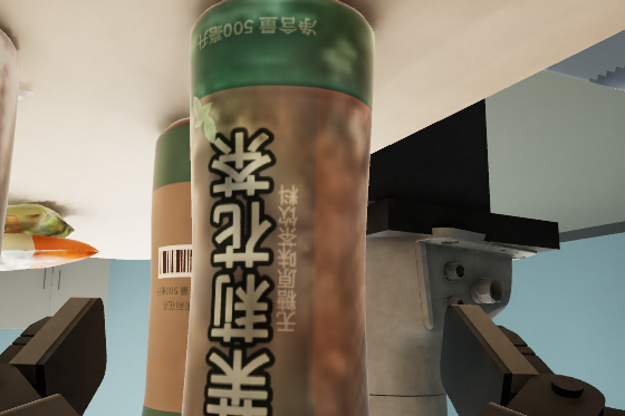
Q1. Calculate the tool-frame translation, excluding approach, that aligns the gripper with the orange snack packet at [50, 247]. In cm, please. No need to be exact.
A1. Left: 20 centimetres and down: 8 centimetres

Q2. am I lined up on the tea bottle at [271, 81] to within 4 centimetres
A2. No

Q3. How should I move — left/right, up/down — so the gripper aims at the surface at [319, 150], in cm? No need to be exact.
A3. Right: 1 centimetre and up: 4 centimetres

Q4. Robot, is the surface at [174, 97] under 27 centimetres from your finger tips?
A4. Yes

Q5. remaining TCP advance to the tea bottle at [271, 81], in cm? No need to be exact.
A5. 4 centimetres

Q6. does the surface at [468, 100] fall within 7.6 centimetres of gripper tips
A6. No

